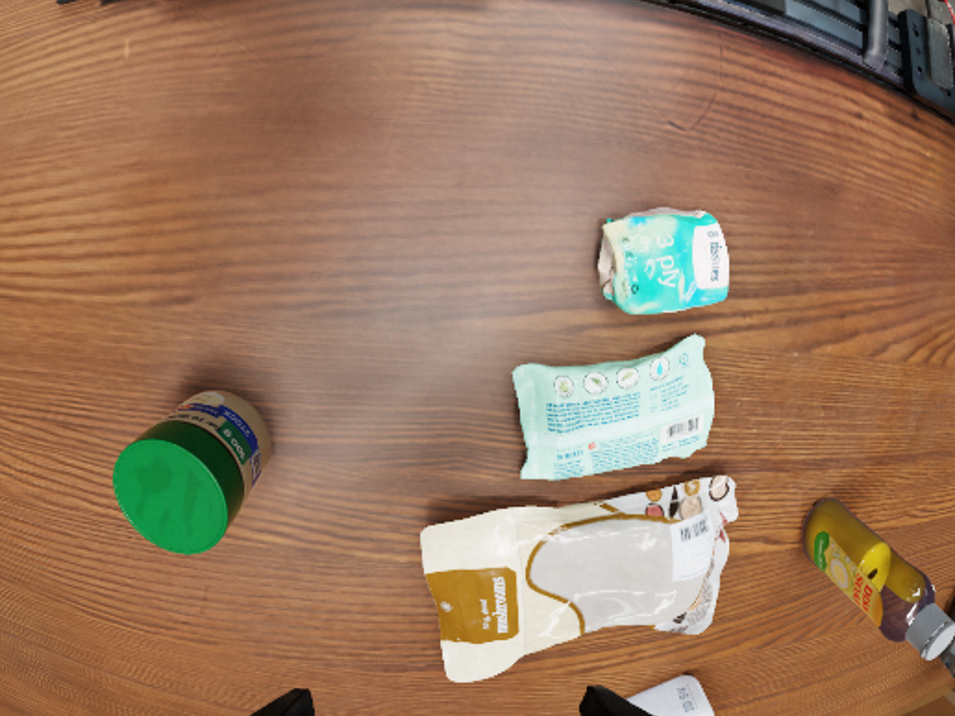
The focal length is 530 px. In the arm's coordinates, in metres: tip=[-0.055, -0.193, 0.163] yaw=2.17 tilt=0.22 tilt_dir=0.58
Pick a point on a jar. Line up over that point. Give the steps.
Jar: pixel (250, 432)
Where the gripper would land: (440, 447)
Offset right in the image ≈ -0.108 m
Offset up in the image ≈ 0.019 m
Image right, in the arm's axes = (cos(yaw), sin(yaw)) = (cos(2.17), sin(2.17)) = (-0.564, 0.826)
Image up, in the arm's axes = (-sin(yaw), cos(yaw)) = (-0.826, -0.564)
Move = offset right · image right + offset up · image up = -0.108 · (-0.564, 0.826) + 0.019 · (-0.826, -0.564) = (0.045, -0.100) m
Goal = tip + move = (-0.055, -0.193) + (0.045, -0.100) = (-0.010, -0.293) m
Distance to move = √(0.045² + (-0.100)²) = 0.110 m
Lined up already (within 0.02 m)? 0.110 ≥ 0.02, so no
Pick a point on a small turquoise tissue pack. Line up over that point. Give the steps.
Small turquoise tissue pack: pixel (652, 248)
Where the gripper would land: (440, 447)
Offset right in the image ≈ 0.113 m
Offset up in the image ≈ 0.124 m
Image right, in the arm's axes = (cos(yaw), sin(yaw)) = (cos(2.17), sin(2.17)) = (-0.564, 0.826)
Image up, in the arm's axes = (-sin(yaw), cos(yaw)) = (-0.826, -0.564)
Move = offset right · image right + offset up · image up = 0.113 · (-0.564, 0.826) + 0.124 · (-0.826, -0.564) = (-0.166, 0.023) m
Goal = tip + move = (-0.055, -0.193) + (-0.166, 0.023) = (-0.221, -0.170) m
Distance to move = √((-0.166)² + 0.023²) = 0.168 m
Lined up already (within 0.02 m)? 0.168 ≥ 0.02, so no
